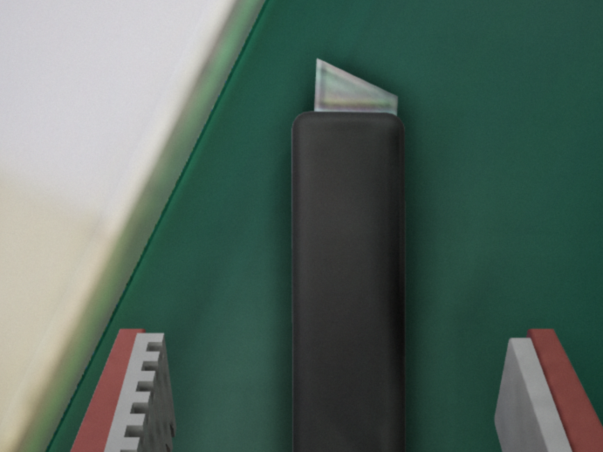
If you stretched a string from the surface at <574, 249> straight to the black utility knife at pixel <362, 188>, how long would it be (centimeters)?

5.0 centimeters

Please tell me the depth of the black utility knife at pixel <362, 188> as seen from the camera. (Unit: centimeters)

15.5 centimeters

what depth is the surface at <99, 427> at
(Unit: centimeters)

10.0 centimeters

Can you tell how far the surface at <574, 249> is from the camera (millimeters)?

168 millimeters

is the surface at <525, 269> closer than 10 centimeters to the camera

No

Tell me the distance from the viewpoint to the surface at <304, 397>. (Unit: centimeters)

15.6 centimeters

